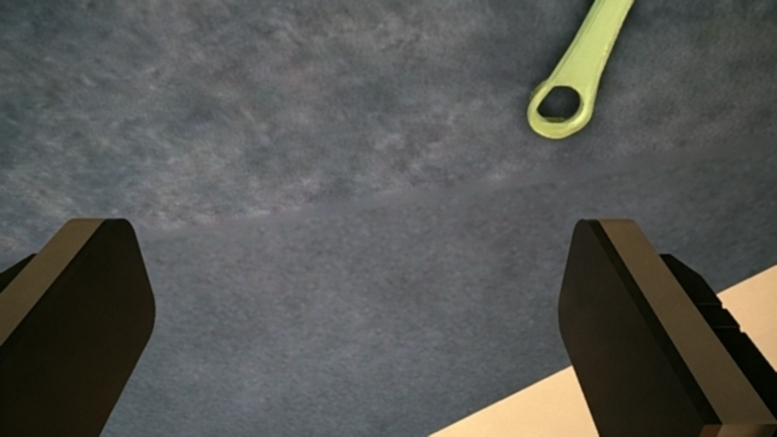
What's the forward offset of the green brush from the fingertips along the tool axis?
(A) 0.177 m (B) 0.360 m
A

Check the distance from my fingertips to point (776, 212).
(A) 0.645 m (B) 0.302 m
B

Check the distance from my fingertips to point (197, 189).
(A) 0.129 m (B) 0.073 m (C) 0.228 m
C

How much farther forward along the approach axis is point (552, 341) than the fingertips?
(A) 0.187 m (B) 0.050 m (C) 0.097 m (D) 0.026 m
A

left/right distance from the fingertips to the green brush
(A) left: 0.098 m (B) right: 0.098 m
B

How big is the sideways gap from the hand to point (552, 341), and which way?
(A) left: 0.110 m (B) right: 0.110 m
B

